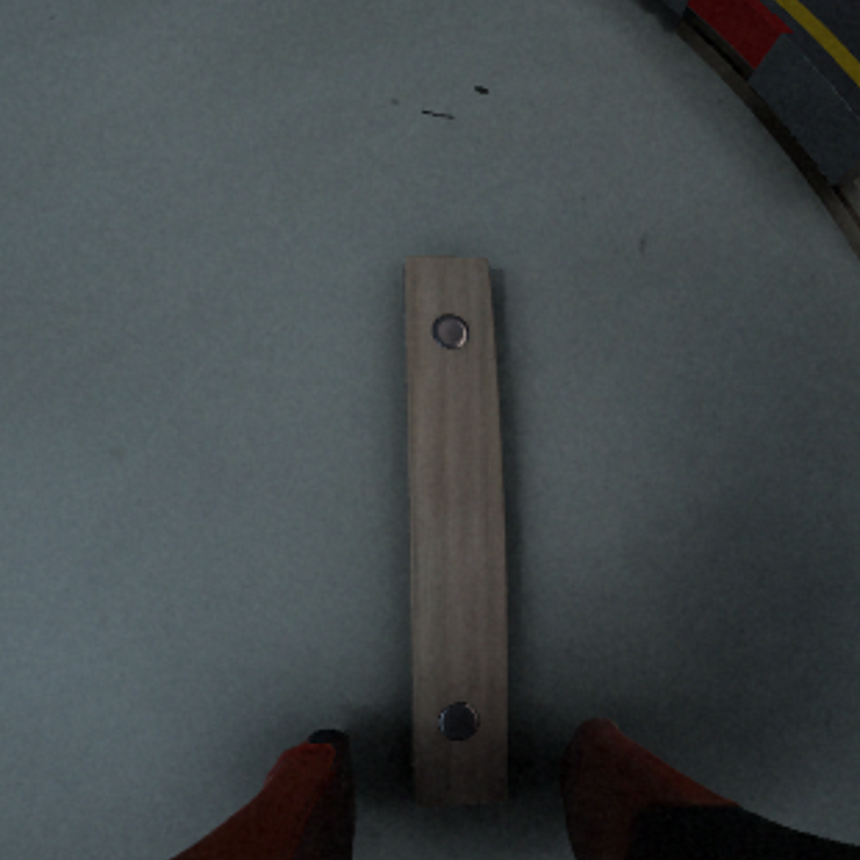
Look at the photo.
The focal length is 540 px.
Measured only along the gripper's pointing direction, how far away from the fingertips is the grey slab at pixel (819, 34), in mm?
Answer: Approximately 27 millimeters.
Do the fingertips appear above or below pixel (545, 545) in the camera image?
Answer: The fingertips appear below pixel (545, 545) in the camera image.
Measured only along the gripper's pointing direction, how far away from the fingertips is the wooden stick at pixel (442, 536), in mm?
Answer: Approximately 13 millimeters.
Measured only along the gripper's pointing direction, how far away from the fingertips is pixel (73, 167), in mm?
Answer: Approximately 40 millimeters.
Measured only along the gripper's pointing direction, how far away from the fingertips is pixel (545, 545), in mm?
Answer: Approximately 21 millimeters.
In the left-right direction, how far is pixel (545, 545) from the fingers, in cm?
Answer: 1.8 centimeters right or so.
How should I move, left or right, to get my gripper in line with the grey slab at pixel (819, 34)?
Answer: right
